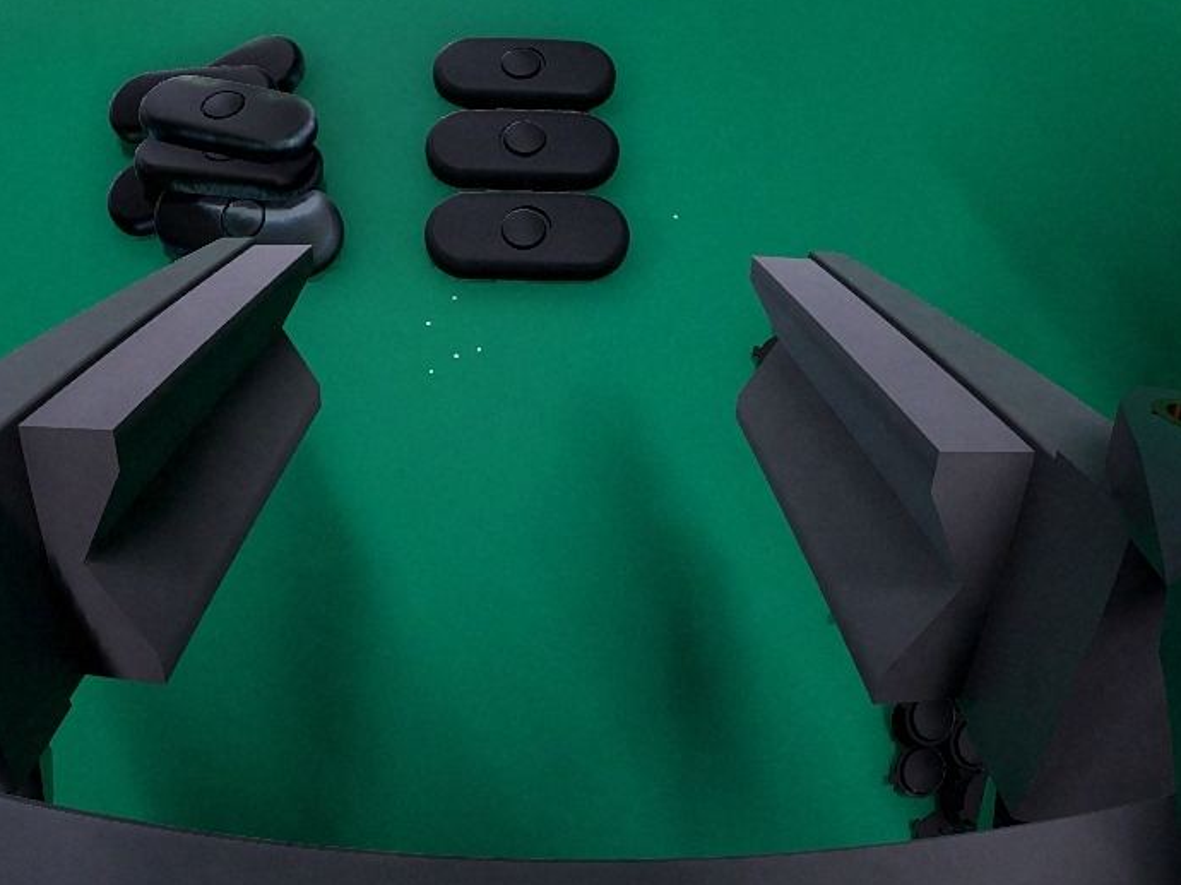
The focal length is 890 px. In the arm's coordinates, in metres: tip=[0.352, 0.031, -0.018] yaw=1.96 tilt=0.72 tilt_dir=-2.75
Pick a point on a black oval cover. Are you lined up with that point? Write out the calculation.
Black oval cover: pixel (474, 221)
Where the gripper would land if it went straight down: (528, 472)
Error right in the picture: about -0.012 m
Error up in the picture: about 0.055 m
Picture right, in the arm's axes = (cos(yaw), sin(yaw)) = (cos(1.96), sin(1.96)) = (-0.379, 0.925)
Picture up, in the arm's axes = (-sin(yaw), cos(yaw)) = (-0.925, -0.379)
Move = error right * picture right + error up * picture up = -0.012 * (-0.379, 0.925) + 0.055 * (-0.925, -0.379) = (-0.046, -0.032) m
New position = tip + move = (0.352, 0.031) + (-0.046, -0.032) = (0.306, -0.001) m
Length of the move = sqrt((-0.046)^2 + (-0.032)^2) = 0.056 m
Lined up (within 0.02 m)? 0.056 >= 0.02, so no
